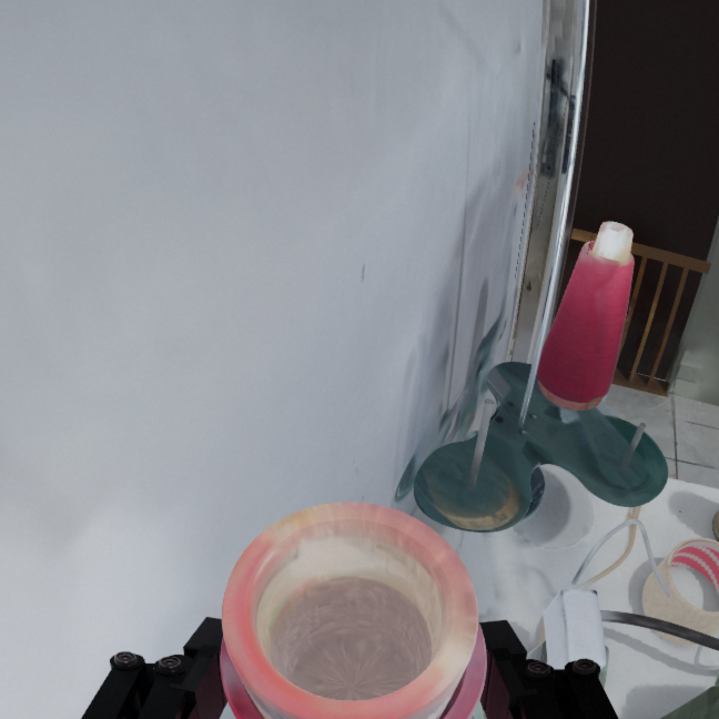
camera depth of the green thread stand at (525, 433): 16.5 inches
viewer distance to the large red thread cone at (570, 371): 16.4 inches
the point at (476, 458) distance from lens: 13.7 inches
